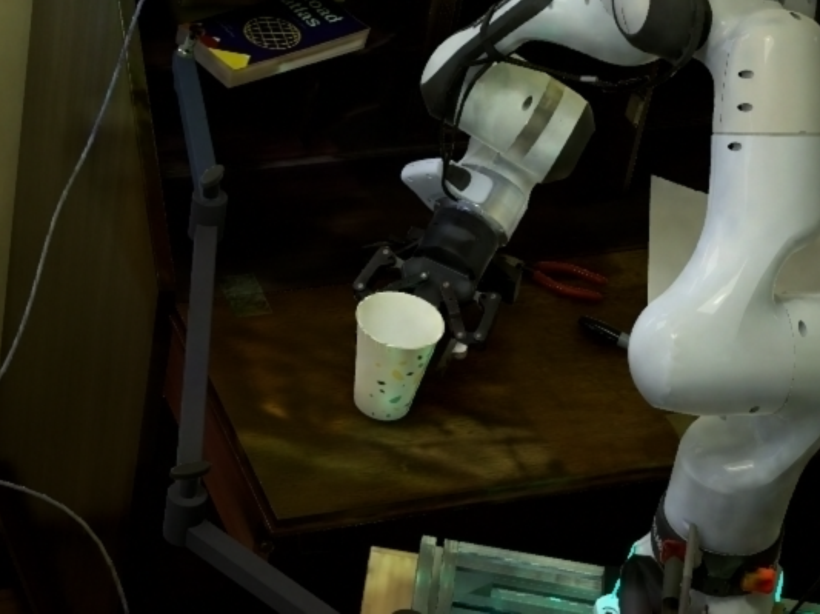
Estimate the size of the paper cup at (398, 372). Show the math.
Actual size: about 12.9 cm
Endpoints: (397, 418), (400, 292)
Apparent size = sqrt((400 - 397)^2 + (418 - 292)^2) = 126 px
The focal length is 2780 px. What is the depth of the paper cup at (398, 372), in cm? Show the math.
Distance from the camera = focal length * actual size / apparent size = 2780 * 12.9 / 126 = 284.6 cm
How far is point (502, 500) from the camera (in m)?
2.801
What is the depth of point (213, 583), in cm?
321.8
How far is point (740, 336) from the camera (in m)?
2.403
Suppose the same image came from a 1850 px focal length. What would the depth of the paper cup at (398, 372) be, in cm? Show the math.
Distance from the camera = focal length * actual size / apparent size = 1850 * 12.9 / 126 = 189.4 cm
